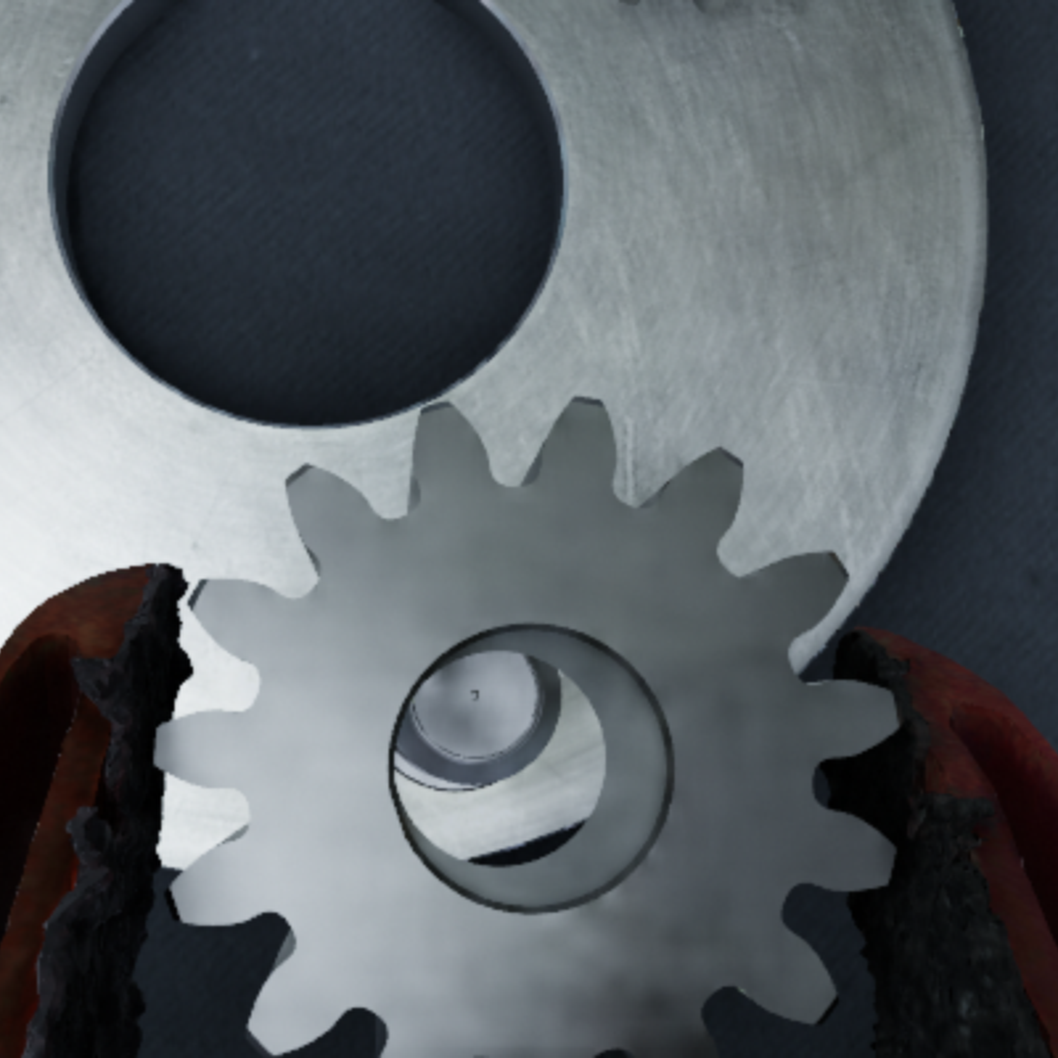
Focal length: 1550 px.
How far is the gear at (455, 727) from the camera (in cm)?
8.6
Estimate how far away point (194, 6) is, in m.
0.163
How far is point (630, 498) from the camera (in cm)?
15.2
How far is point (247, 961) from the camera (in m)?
0.152
